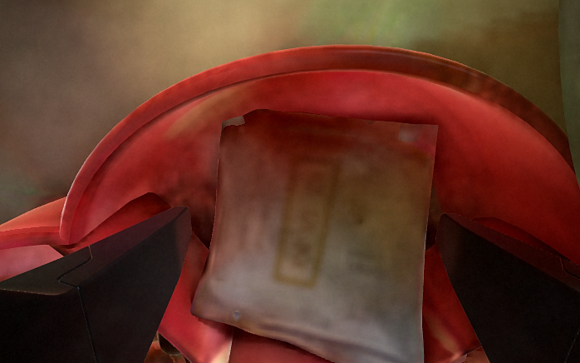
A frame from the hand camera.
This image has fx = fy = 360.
1. Could you estimate how far the surface at (x=543, y=279) is from the camera? (Unit: millimetres)
71
2. Length of the straight line joining the surface at (x=543, y=279) and the snack packet at (x=334, y=206)? (Unit: millimetres)
55
3. For this image, is the camera closer to the surface at (x=9, y=150) or not, when compared with the snack packet at (x=334, y=206)? Yes or no?
no
4. Range to the surface at (x=22, y=287)? (Unit: millimetres)
60
